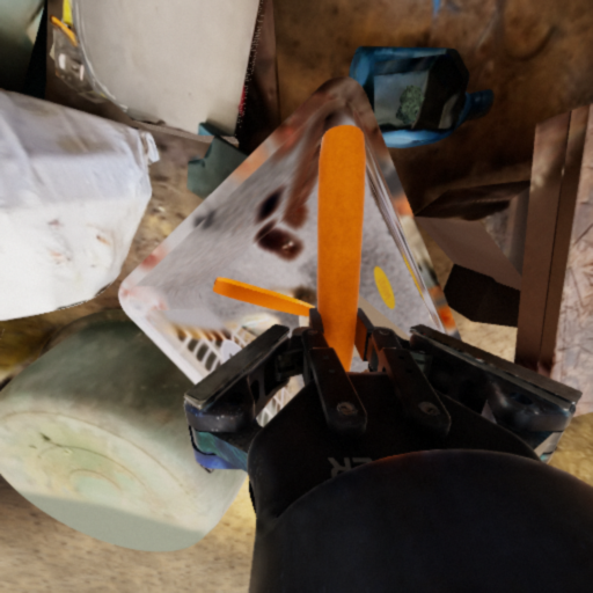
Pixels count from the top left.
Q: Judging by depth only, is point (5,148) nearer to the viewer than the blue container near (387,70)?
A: Yes.
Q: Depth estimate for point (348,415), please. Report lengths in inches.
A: 2.6in.
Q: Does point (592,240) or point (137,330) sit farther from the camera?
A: Point (137,330).
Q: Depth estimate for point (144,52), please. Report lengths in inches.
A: 12.1in.
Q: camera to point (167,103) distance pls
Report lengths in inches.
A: 12.9in.
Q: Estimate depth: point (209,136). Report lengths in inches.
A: 13.5in.
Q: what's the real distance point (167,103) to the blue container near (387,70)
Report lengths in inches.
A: 12.5in.
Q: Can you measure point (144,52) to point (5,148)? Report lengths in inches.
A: 8.5in.
